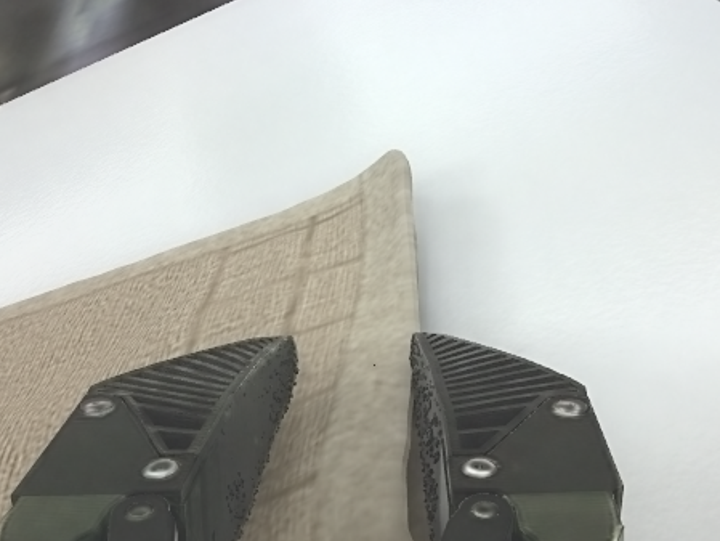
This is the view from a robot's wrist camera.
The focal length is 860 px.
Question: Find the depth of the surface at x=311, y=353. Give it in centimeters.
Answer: Somewhere near 21.3 centimetres.

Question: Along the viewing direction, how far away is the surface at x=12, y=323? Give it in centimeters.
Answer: The camera is 30.0 centimetres from the surface at x=12, y=323.

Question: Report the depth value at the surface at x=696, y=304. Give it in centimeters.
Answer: Around 20.2 centimetres.

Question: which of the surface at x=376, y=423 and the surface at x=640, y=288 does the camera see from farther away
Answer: The surface at x=640, y=288 is the more distant one.

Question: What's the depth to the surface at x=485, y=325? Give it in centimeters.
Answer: It's about 22.5 centimetres away.

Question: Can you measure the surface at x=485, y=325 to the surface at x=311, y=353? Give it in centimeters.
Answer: Roughly 4.7 centimetres in a straight line.

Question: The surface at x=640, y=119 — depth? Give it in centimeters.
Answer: Approximately 26.5 centimetres.

